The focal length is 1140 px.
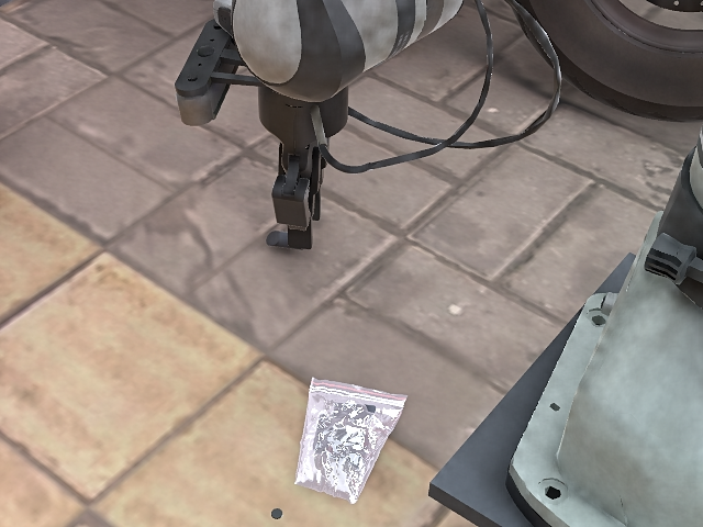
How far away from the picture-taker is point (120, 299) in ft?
3.293

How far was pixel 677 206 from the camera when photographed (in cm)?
56.8

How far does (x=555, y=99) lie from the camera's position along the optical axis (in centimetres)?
80.2

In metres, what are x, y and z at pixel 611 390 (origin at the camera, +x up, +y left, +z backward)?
(-0.062, -0.128, -0.561)

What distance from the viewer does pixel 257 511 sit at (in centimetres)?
84.5

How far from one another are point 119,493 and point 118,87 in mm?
540

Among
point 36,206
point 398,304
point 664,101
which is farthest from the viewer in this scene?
point 664,101

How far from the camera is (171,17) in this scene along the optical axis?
4.448 ft

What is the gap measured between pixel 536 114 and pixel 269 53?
56.0cm

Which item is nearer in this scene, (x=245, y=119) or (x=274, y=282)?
(x=274, y=282)

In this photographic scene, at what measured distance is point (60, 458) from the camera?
34.42 inches

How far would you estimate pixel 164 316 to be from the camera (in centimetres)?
99.0

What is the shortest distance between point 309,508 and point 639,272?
14.20 inches

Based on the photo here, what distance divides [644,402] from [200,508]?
1.327 feet

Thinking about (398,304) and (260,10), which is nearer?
(260,10)

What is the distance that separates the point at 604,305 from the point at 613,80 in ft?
1.963

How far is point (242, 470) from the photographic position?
0.872m

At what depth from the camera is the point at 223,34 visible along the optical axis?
3.137 feet

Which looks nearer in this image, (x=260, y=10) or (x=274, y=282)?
(x=260, y=10)

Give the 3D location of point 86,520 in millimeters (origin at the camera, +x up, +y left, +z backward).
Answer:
(-188, 194, -834)

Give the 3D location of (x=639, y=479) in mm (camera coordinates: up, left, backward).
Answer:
(-105, -140, -553)

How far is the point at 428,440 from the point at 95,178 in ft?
1.467

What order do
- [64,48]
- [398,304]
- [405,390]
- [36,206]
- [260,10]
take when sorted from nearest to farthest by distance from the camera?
[260,10] → [405,390] → [398,304] → [36,206] → [64,48]
